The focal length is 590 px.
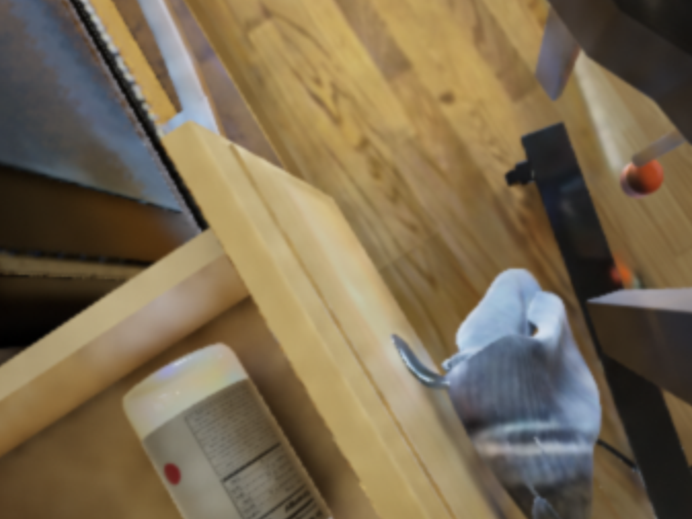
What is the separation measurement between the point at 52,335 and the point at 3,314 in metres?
0.128

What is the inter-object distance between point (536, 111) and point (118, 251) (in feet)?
2.686

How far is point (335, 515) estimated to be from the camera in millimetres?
306

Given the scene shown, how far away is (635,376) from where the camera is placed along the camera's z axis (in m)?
0.864

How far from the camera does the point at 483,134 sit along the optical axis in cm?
102.5

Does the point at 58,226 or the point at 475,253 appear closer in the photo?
the point at 58,226

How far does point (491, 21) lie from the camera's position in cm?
103.3

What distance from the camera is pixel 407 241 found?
3.450 feet

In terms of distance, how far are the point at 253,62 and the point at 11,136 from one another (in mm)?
855

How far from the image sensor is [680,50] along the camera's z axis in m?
0.125

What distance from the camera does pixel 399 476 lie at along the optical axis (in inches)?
7.08

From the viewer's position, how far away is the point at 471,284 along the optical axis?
3.334 ft

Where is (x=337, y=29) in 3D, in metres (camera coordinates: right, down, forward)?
(-0.008, -0.427, 1.110)

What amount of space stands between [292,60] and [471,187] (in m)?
0.414

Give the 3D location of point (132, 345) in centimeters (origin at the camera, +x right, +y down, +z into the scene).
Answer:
(-9.6, 4.0, 29.4)

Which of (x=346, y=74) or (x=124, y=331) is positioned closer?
(x=124, y=331)

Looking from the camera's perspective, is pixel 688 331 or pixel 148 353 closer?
pixel 148 353
